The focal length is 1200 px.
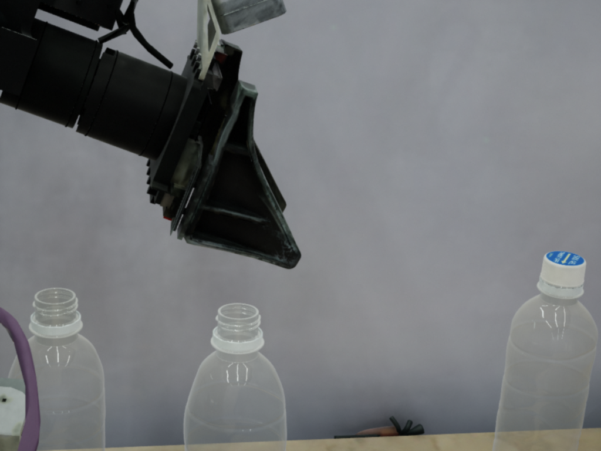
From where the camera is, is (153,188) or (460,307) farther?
(460,307)

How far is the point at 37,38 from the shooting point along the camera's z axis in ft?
2.373

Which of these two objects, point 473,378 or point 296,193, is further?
point 473,378

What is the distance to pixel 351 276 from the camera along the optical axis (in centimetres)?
99.3

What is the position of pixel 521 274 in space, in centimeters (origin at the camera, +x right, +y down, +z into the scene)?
(18.7, 4.2, 102.0)

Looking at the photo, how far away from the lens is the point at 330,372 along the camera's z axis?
1.022 m

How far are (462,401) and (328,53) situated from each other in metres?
0.337

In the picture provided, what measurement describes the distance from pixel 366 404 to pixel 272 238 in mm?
331

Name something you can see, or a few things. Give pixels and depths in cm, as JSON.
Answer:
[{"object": "clear bottle", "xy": [525, 419], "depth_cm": 85.6}]

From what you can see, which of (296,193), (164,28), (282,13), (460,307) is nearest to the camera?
(282,13)

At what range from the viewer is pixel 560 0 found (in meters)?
0.940

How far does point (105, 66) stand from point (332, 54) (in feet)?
0.790

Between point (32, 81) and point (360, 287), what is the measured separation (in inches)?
14.70

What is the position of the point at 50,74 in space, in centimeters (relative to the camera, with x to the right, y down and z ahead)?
(-15.0, -9.0, 72.2)

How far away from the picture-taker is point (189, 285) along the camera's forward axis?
3.186 ft

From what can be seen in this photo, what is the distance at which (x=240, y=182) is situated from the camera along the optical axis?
735 millimetres

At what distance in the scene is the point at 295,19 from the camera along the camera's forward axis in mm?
910

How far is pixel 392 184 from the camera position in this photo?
97.1 centimetres
